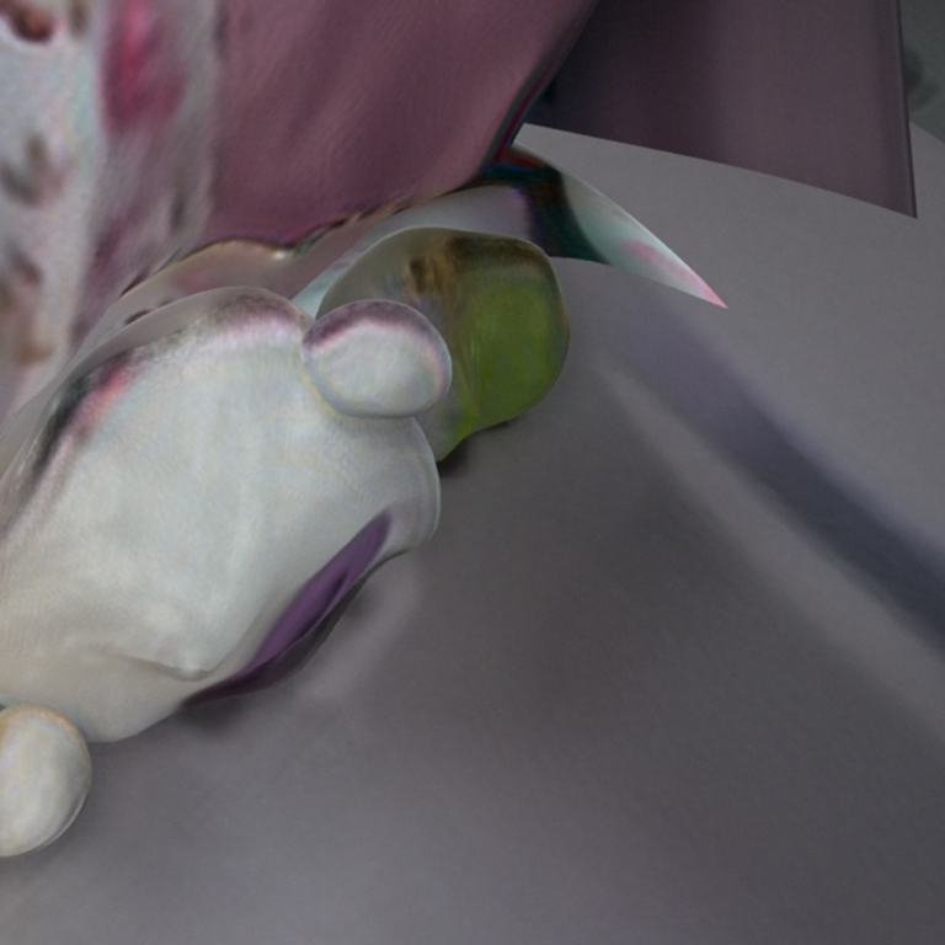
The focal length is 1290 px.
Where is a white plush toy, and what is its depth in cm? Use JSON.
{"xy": [260, 486], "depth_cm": 29.6}
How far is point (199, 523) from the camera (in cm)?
29.5
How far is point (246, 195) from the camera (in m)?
0.318
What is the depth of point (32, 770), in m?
0.348
